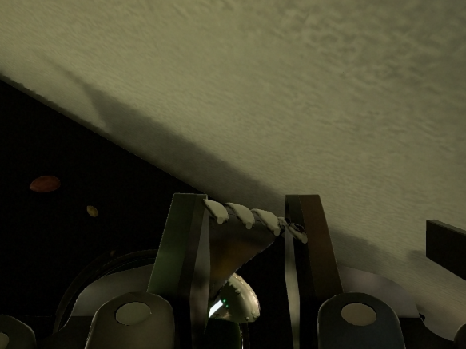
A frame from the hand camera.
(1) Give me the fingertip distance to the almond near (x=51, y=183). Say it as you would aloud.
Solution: two hundred seventy-three millimetres
